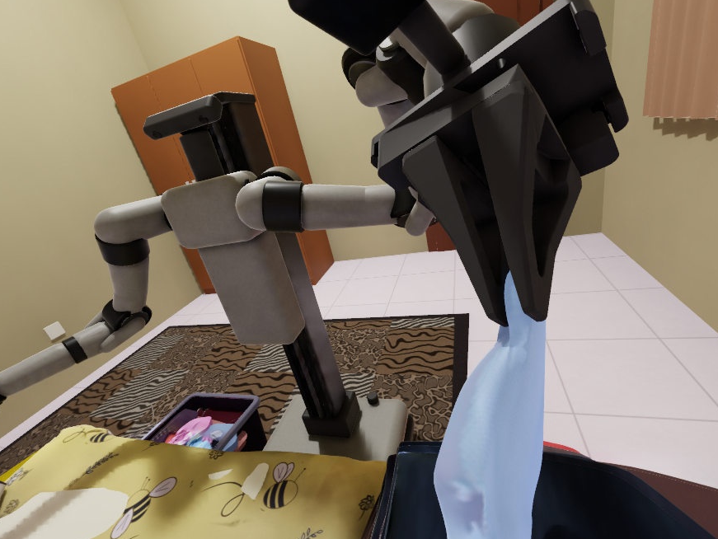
depth at pixel (247,257): 70 cm.
the pink blouse located at (185,432) camera depth: 116 cm.
camera depth of the laundry basket located at (241,402): 131 cm.
pixel (293,209) depth value: 52 cm.
pixel (476,104) camera depth: 12 cm.
